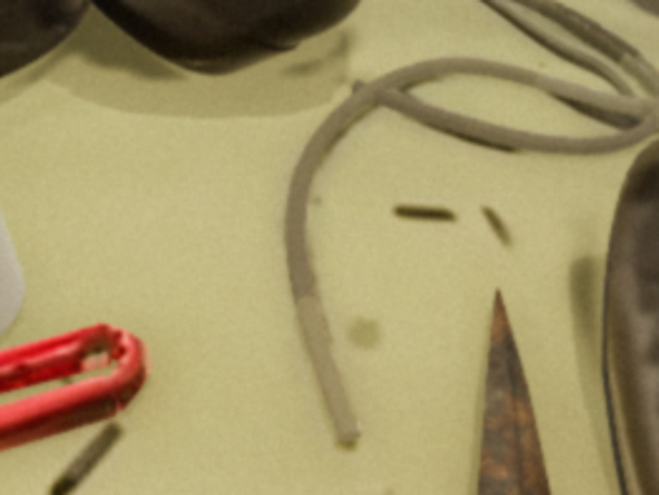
**Question:** Now determine: the spot at (655, 74) or the spot at (310, 272), which is farther from the camera?
**Answer:** the spot at (655, 74)

**Question:** Give the depth of the spot at (54, 400) relative to the camera. [mm]
**Answer:** about 143 mm

**Question:** Along the viewing direction, how far away is the spot at (210, 23)? [mm]
**Answer:** about 182 mm

**Question:** What's the distance to the spot at (308, 167) from the camera position? [mm]
**Answer:** about 193 mm

